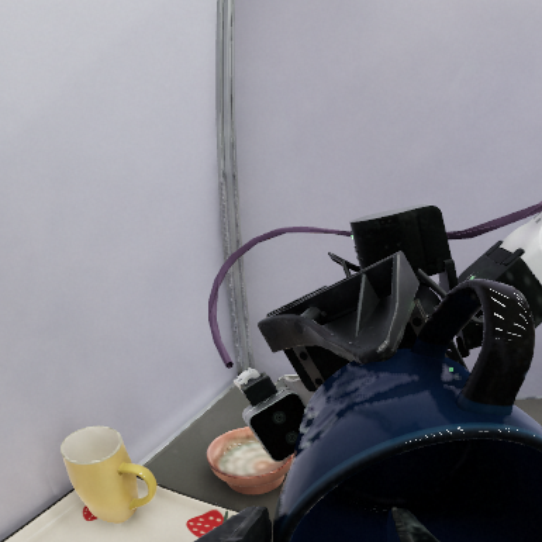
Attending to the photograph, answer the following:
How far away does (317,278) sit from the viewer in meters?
0.794

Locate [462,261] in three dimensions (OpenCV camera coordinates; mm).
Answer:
(336, -12, 669)

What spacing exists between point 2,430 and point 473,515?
48.3cm

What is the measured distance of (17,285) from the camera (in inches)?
16.72

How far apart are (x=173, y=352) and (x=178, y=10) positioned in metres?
0.605

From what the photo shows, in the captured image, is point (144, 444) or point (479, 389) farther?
point (144, 444)

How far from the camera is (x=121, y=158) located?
566 millimetres

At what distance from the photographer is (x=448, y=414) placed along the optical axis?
89 mm

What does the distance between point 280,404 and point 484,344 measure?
212 mm

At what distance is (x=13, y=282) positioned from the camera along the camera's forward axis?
41.9cm

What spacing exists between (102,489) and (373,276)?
40.0 centimetres

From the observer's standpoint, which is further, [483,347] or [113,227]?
[113,227]

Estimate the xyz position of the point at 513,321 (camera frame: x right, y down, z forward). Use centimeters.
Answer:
(5.7, 1.4, 8.5)

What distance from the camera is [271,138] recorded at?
772 mm

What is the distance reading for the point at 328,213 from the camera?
29.74 inches

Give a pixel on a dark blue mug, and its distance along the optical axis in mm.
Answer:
(500, 472), 132 mm

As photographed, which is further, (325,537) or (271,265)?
(271,265)

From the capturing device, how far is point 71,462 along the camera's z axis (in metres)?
0.395
